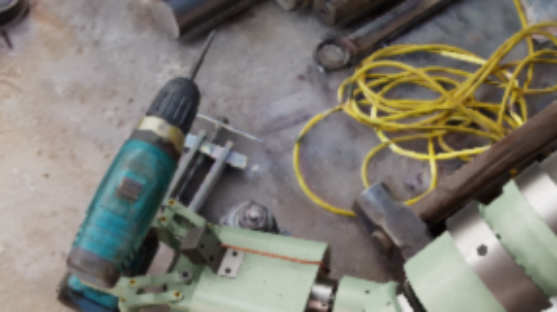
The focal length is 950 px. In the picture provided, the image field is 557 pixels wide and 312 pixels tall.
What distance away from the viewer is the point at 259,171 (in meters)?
1.06

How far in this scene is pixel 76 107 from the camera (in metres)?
1.05

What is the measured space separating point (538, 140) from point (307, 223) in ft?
0.90

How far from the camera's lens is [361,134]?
110.6 centimetres

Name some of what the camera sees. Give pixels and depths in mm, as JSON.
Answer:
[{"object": "hammer", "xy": [398, 235], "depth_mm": 1002}, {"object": "teal cordless drill", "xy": [107, 258], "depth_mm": 733}, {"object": "steel gear puller", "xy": [222, 159], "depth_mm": 1025}, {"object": "yellow extension cord", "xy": [394, 49], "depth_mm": 1168}]

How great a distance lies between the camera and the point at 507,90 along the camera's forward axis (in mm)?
1137

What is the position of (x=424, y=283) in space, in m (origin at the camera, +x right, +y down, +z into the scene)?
(0.065, 0.058, 0.434)

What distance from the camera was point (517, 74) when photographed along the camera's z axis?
114.5cm

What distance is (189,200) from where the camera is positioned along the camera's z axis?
1.02m

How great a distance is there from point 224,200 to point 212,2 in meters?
0.24

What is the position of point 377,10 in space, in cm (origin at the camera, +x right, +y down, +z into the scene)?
(12.1, -18.0, 120.0)

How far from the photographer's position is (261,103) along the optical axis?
1101mm

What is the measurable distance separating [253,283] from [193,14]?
16.60 inches

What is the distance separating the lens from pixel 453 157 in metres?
1.11
